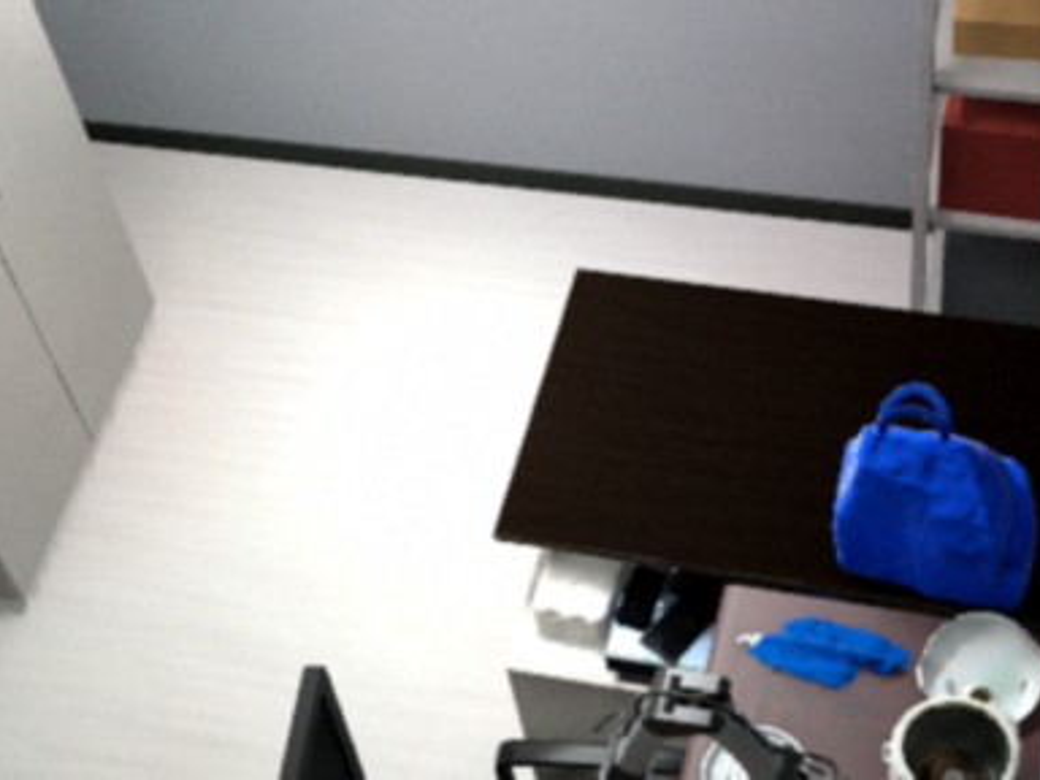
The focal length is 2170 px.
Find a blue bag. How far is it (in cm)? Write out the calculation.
Position in the image: (922, 507)
Opposite edges: (842, 471), (1034, 514)
Size in the image = √((1034 − 842)² + (514 − 471)²) = 197 px
Physical size ≈ 33.8 cm
Depth = focal length × physical size ÷ size in the image = 2170 × 33.8 ÷ 197 = 372.3 cm
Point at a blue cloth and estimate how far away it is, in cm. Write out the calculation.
Position in the image: (830, 643)
Opposite edges: (755, 633), (895, 671)
Size in the image = √((895 − 755)² + (671 − 633)²) = 145 px
Physical size ≈ 25.7 cm
Depth = focal length × physical size ÷ size in the image = 2170 × 25.7 ÷ 145 = 384.6 cm
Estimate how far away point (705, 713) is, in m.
3.372
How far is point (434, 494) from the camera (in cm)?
509.7
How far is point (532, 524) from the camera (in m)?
4.094
